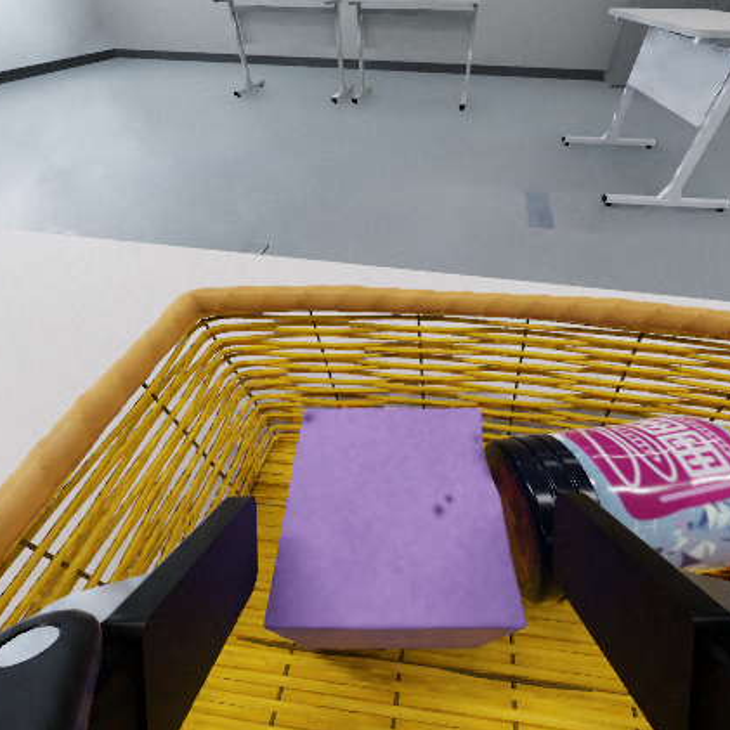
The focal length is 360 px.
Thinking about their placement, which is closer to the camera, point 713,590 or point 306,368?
point 713,590

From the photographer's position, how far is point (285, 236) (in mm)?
1821

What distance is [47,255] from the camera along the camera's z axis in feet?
1.031

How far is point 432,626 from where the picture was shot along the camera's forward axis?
7.8cm

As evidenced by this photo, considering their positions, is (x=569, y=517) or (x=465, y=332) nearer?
(x=569, y=517)

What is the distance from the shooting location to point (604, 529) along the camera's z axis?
0.202ft

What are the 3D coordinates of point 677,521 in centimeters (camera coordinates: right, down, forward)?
(9.1, 4.5, 9.7)

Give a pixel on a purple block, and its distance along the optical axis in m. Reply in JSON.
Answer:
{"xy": [363, 512], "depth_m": 0.095}

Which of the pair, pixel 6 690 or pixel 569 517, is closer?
pixel 6 690

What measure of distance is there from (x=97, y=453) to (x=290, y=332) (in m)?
0.076

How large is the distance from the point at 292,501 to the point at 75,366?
0.658ft

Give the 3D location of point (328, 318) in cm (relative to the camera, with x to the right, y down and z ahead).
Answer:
(-1.3, -2.0, 15.3)

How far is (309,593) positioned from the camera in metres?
0.085

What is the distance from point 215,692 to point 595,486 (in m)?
0.135

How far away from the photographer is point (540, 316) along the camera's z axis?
0.139 metres

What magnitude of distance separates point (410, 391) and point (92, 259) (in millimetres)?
296

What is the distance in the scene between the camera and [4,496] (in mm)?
97

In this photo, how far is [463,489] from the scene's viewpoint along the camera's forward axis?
0.097 m
